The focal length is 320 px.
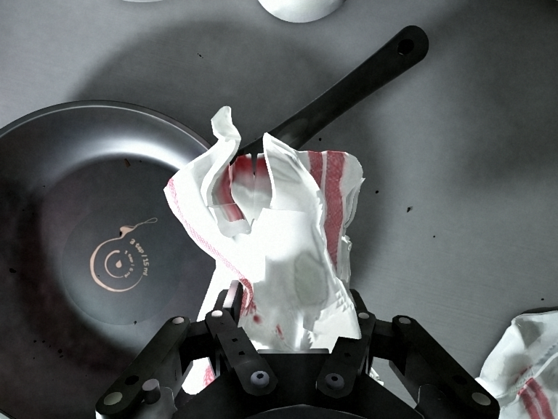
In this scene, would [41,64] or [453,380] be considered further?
[41,64]

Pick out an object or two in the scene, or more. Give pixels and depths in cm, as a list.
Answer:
- crumpled white towel (273,236): 15.2 cm

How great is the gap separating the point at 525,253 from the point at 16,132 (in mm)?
521

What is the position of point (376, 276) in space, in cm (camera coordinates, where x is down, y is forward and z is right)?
(7.2, 34.7, 10.4)

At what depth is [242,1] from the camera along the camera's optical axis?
0.353 metres

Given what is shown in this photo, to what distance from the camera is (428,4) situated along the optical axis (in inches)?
13.80

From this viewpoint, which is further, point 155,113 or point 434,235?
point 434,235

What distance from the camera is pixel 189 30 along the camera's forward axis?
35.3 cm

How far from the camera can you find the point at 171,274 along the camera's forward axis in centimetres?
34.2

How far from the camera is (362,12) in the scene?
0.351 metres

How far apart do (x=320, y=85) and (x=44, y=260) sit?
34.9 centimetres

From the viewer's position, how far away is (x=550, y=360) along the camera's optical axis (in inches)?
12.62

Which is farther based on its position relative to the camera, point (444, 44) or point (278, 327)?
point (444, 44)

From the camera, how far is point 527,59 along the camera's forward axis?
348 millimetres

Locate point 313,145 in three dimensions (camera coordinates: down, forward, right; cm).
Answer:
(-6.8, 34.9, 3.7)

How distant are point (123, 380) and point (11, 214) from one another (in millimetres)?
321

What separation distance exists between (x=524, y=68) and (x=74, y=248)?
51.7 centimetres

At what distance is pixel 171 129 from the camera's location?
303 millimetres
